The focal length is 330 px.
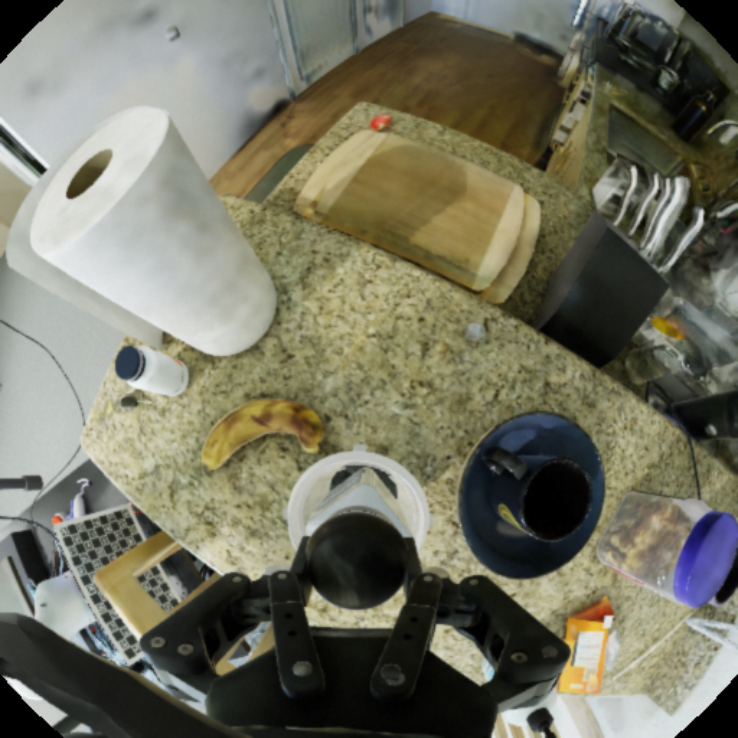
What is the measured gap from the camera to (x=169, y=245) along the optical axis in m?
0.192

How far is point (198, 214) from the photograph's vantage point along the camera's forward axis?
204 mm

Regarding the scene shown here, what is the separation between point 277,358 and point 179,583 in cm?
58.1

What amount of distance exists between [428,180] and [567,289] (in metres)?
0.326

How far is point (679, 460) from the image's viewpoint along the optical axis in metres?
0.352

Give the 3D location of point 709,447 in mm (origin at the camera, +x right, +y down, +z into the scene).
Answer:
(796, 183, 457)

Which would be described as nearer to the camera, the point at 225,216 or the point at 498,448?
the point at 225,216

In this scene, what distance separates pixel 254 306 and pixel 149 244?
0.173 meters

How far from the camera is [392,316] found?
407mm

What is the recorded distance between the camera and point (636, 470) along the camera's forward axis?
355 millimetres

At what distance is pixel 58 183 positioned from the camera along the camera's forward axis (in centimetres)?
14.4

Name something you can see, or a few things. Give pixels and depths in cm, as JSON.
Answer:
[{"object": "dark mug", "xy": [552, 495], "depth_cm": 33.1}, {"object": "knife block", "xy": [581, 290], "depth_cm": 37.9}, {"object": "white paper towel roll", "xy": [136, 212], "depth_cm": 14.9}, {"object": "jar", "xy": [659, 539], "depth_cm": 23.6}, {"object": "banana", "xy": [291, 415], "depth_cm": 35.3}, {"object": "wooden cutting board", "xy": [531, 209], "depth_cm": 55.0}]

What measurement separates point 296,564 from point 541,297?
0.572m

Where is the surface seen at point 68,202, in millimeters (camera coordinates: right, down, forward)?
(-204, -113, 136)

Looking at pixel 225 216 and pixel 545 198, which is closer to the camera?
pixel 225 216

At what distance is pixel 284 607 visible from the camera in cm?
9.1

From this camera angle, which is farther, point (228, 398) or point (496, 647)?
point (228, 398)

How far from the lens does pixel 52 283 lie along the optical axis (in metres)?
0.196
